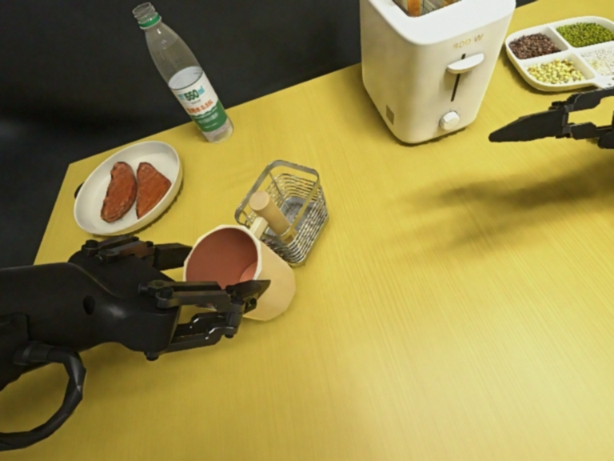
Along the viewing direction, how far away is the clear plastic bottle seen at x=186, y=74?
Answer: about 41.5 cm
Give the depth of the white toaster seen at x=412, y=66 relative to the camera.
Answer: about 32.1 cm
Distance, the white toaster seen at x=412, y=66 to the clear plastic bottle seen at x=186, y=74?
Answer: about 34.1 cm
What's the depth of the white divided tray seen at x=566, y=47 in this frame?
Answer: about 43.6 cm
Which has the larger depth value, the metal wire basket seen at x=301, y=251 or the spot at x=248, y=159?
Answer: the spot at x=248, y=159
